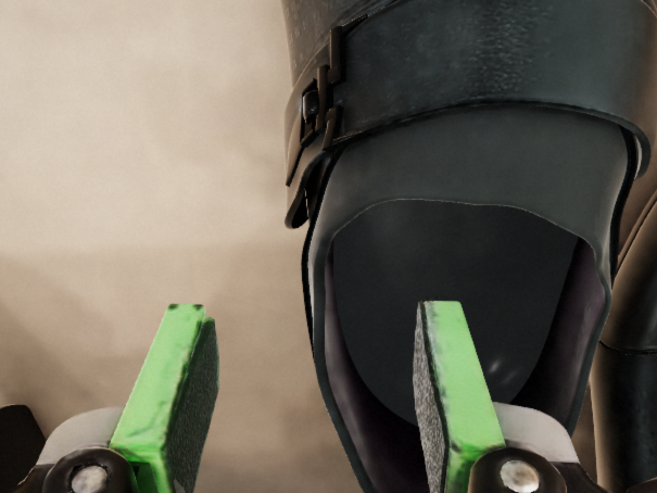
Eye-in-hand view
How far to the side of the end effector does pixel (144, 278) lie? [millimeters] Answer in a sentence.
Seen from the wrist camera, pixel (144, 278) is offset from the fingertips by 74 mm left.
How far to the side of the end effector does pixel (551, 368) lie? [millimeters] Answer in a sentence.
Seen from the wrist camera, pixel (551, 368) is offset from the fingertips by 68 mm right.
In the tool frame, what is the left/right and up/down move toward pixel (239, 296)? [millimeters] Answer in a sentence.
The alignment correction needed for pixel (239, 296) in the tool frame is 35 mm left and 61 mm down.
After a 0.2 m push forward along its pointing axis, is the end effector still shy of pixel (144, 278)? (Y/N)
N
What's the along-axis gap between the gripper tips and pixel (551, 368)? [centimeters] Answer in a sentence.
Along the tool axis, pixel (551, 368) sits beyond the tool tip by 3.4 cm.
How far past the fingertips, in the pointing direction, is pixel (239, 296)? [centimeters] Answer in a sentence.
The approach depth from the fingertips to pixel (239, 296) is about 10.3 cm.
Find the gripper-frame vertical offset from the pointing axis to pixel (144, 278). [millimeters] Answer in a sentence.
For the arm to point straight at pixel (144, 278), its up/down shift in the end effector's frame is 55 mm down.
